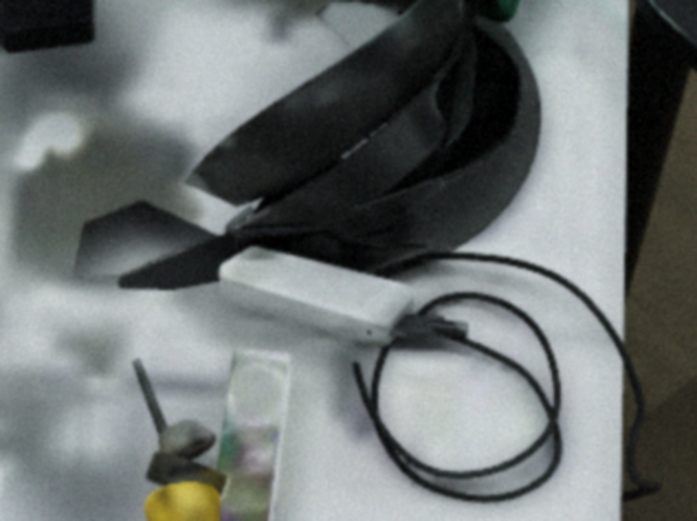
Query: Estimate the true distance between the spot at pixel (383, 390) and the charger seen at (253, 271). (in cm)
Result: 9 centimeters
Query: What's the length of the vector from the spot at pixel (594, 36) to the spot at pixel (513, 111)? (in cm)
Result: 9 centimeters
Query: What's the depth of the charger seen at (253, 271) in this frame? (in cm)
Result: 123 centimeters
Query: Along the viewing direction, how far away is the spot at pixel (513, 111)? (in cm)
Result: 127 centimeters
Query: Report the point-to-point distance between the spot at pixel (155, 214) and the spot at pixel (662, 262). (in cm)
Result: 90 centimeters
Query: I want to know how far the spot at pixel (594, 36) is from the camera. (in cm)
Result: 133 centimeters
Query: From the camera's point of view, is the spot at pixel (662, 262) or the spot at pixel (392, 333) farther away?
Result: the spot at pixel (662, 262)
